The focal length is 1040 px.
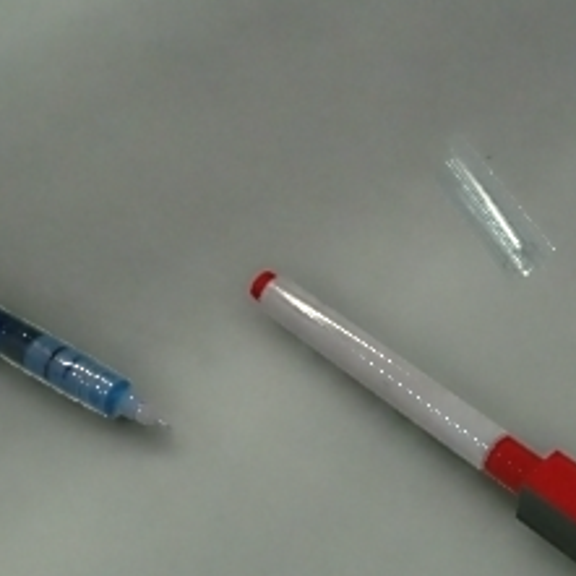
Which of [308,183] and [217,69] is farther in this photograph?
[217,69]

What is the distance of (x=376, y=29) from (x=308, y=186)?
0.075 metres

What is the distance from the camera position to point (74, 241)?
0.889 ft

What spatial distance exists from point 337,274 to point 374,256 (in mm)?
11

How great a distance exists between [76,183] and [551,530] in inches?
6.25

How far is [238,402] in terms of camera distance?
0.232 meters

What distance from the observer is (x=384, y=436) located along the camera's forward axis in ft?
0.731

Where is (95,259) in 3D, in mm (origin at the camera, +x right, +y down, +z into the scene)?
(-49, -7, 266)

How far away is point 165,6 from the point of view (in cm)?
34.5

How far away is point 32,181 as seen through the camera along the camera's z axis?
288 mm

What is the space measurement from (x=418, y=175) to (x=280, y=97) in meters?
0.053

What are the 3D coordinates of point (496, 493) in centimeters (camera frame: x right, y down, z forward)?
(4.3, 4.3, 21.1)

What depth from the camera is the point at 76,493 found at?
0.714 ft

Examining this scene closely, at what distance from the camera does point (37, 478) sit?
221 millimetres

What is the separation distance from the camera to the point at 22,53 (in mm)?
331
